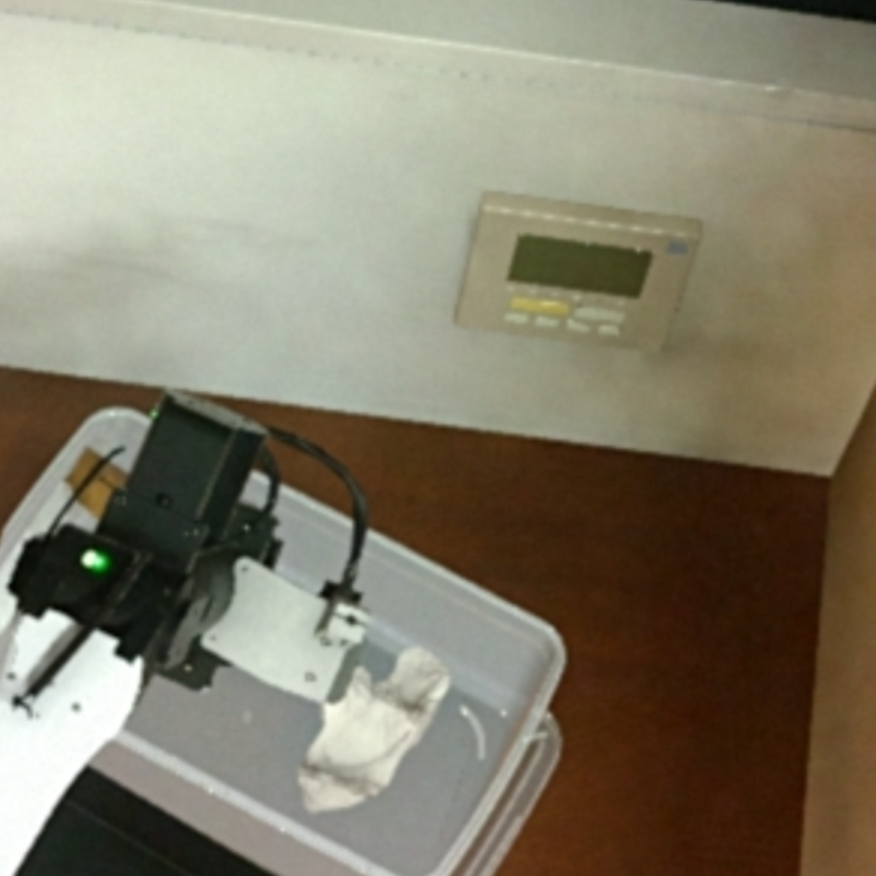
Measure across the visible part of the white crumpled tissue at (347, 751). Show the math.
Physical size: about 11.6 cm
Edge pixels: (307, 809), (421, 648)
Size in the image = sqrt((421 - 307)^2 + (809 - 648)^2) = 197 px
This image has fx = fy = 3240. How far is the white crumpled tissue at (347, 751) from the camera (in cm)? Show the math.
Depth = focal length * physical size / size in the image = 3240 * 11.6 / 197 = 190.8 cm
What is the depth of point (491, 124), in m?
1.771
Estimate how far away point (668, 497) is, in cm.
202.9
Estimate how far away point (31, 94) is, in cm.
178.7
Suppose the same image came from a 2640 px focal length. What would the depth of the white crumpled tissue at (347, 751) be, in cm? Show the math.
Depth = focal length * physical size / size in the image = 2640 * 11.6 / 197 = 155.5 cm
